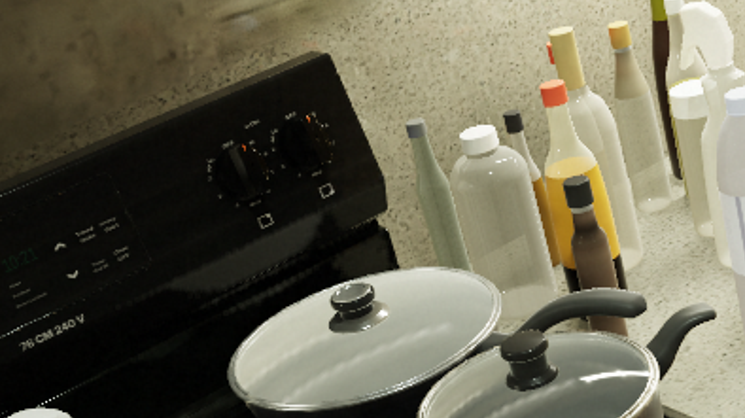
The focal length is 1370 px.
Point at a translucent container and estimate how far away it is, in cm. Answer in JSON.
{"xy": [492, 233], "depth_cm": 148.1}
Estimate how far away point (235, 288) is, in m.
1.376
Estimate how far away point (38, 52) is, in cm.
133.1
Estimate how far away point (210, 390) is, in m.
1.387
